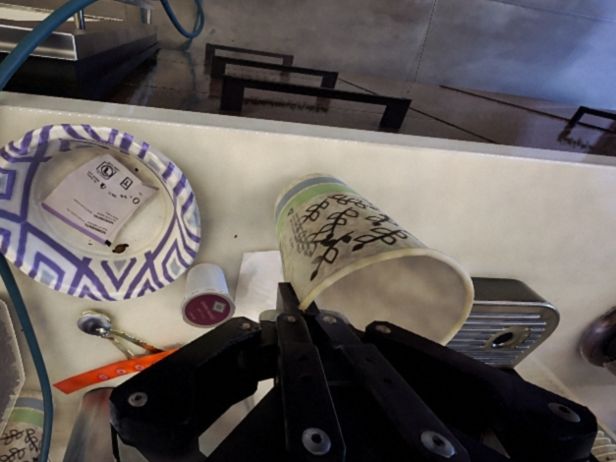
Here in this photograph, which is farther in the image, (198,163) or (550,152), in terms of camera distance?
(550,152)

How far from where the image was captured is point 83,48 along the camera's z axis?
0.21 metres

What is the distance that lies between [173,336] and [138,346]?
4.5 centimetres

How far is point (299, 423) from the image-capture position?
0.07m

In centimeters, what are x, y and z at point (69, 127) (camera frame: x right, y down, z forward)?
(-14.1, -6.1, 14.9)

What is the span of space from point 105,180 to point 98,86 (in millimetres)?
132

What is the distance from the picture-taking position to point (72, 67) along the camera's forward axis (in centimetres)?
20.5

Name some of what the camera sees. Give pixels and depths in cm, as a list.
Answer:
- coffee pod (201, 304): 25.1 cm
- bowl (158, 241): 24.5 cm
- blue cable (30, 43): 16.6 cm
- paper packet (94, 213): 21.1 cm

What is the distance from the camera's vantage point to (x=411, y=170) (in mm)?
297

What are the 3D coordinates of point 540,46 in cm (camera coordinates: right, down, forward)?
(72.9, -61.8, 128.2)

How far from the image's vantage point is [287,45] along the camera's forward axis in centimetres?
97.6

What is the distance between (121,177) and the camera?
0.20m

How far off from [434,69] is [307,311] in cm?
126.9

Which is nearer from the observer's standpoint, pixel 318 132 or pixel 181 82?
pixel 318 132

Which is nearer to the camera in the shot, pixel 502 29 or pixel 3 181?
pixel 3 181

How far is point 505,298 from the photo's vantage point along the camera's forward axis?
15.37 inches

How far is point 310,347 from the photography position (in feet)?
0.33

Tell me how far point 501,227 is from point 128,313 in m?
0.40
